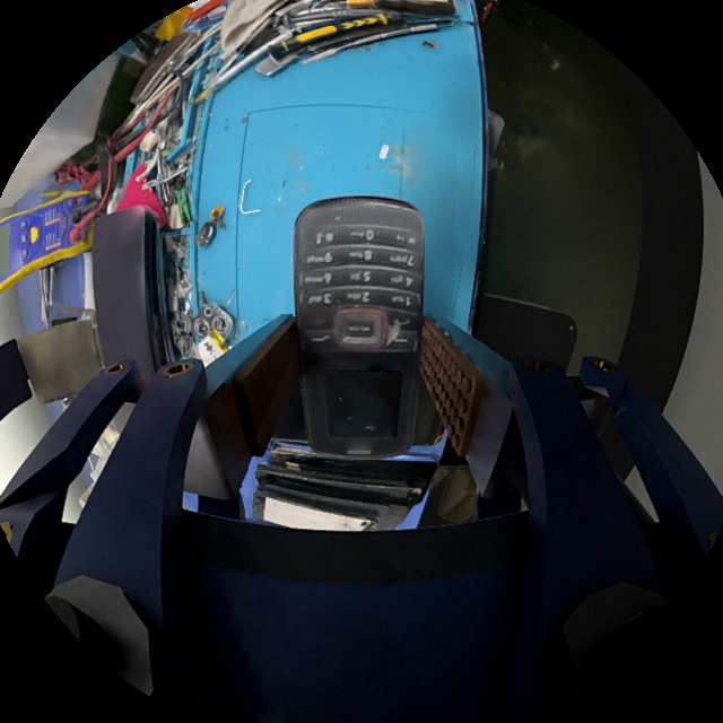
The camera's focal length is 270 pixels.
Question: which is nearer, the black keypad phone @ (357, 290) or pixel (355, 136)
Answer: The black keypad phone @ (357, 290).

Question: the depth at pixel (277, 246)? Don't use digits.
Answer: One hundred seventy-four millimetres.

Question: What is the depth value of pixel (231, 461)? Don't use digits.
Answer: Forty-six millimetres.

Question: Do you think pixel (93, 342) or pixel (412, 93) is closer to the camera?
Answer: Pixel (412, 93).

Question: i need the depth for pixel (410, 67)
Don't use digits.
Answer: One hundred sixteen millimetres.

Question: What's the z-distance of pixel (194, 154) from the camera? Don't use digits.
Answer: One hundred forty millimetres.

